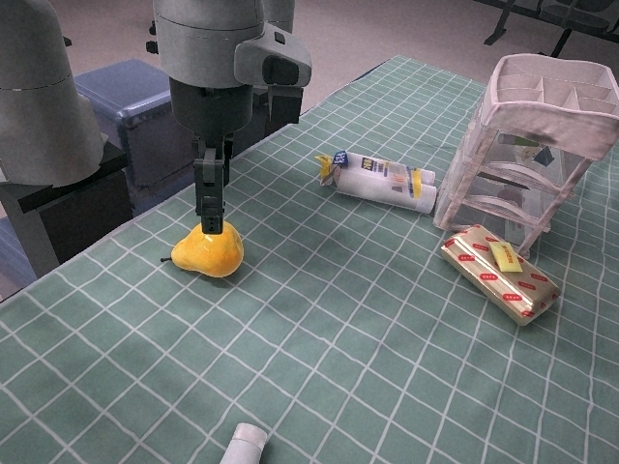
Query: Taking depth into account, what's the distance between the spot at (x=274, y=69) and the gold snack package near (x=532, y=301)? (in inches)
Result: 16.8
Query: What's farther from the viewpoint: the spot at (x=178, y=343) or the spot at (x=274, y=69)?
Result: spot at (x=178, y=343)
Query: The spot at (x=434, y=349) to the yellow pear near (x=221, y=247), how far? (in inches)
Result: 11.4
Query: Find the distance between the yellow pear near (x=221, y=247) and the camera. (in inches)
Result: 19.5
